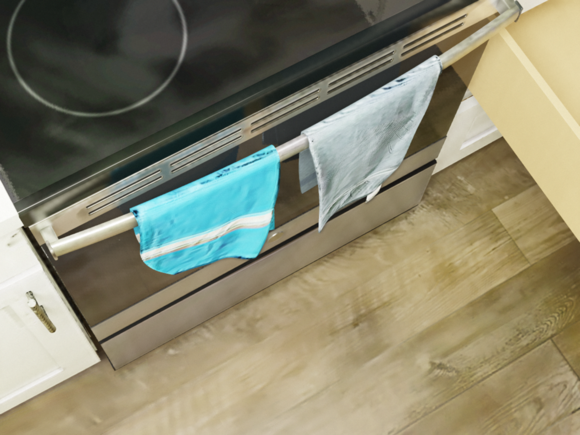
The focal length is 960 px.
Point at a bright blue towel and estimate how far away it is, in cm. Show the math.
Location: (219, 198)
Opposite edges: (141, 256), (277, 194)
Size in the image = sqrt((277 - 141)**2 + (256 - 194)**2) = 149 px
True size ~ 20.7 cm
Distance = focal length * true size / size in the image = 960 * 20.7 / 149 = 133.4 cm
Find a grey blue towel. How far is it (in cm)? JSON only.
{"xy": [388, 114], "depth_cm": 132.8}
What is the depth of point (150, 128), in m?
1.192
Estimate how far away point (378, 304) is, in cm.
206.8
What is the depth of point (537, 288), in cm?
209.5
